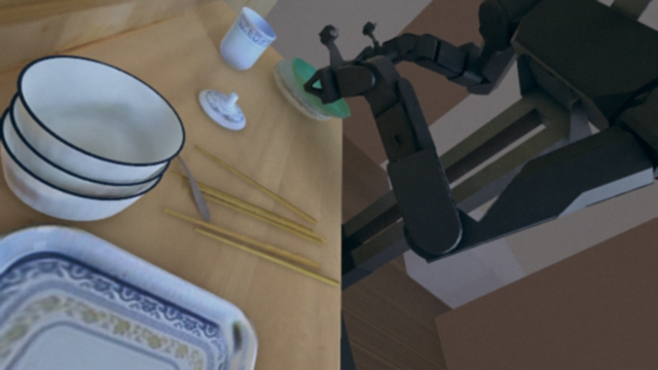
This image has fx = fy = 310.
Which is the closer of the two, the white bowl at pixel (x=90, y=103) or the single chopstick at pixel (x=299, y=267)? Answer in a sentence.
It's the white bowl.
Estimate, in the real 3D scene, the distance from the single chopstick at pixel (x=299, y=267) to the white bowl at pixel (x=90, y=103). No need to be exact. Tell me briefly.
Somewhere around 31 centimeters.
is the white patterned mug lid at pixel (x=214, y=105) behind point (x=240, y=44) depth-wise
No.
